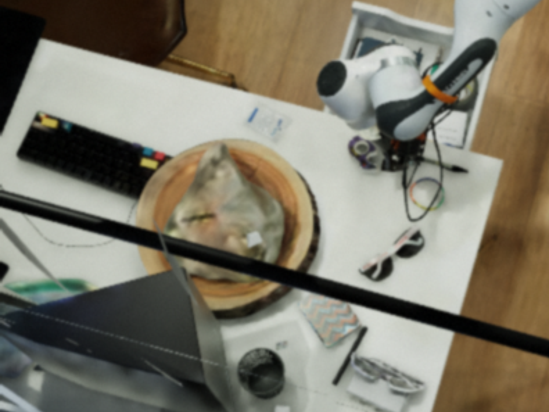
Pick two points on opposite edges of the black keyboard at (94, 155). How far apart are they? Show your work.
True span ≈ 10.4 cm
Endpoints: (85, 182), (102, 133)
Span in the image = sqrt((102 - 85)^2 + (182 - 133)^2) = 52 px
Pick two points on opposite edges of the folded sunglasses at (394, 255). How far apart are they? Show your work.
True span ≈ 13.3 cm
Endpoints: (367, 277), (421, 234)
Span in the image = sqrt((421 - 367)^2 + (277 - 234)^2) = 69 px
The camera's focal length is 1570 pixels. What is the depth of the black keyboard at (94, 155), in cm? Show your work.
Depth = focal length * true span / span in the image = 1570 * 10.4 / 52 = 314.0 cm
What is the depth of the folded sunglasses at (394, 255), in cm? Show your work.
Depth = focal length * true span / span in the image = 1570 * 13.3 / 69 = 302.6 cm
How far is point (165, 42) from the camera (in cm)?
341.3
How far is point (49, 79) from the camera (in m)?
3.130
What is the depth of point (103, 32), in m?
3.456
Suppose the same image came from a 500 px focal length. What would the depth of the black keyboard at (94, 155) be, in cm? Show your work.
Depth = focal length * true span / span in the image = 500 * 10.4 / 52 = 100.0 cm
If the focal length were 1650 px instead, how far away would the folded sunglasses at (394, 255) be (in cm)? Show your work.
Depth = focal length * true span / span in the image = 1650 * 13.3 / 69 = 318.0 cm
